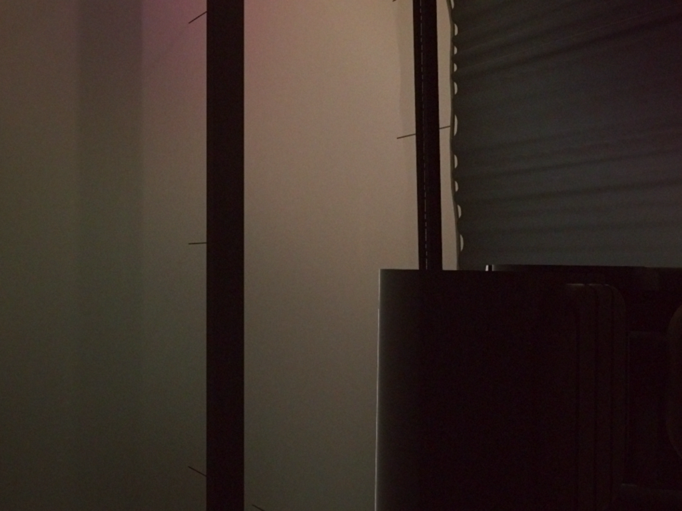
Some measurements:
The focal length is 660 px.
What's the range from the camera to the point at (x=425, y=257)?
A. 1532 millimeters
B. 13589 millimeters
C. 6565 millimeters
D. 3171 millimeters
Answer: A.
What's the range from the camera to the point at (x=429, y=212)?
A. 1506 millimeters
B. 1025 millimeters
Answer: A.
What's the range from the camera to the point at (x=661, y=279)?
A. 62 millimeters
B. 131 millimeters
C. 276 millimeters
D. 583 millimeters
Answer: A.
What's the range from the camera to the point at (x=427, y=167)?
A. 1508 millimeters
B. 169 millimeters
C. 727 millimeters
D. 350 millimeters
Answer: A.
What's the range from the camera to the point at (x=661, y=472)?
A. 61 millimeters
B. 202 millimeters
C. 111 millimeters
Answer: A.
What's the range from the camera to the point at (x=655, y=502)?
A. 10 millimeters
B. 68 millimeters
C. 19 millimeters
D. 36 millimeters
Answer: B.
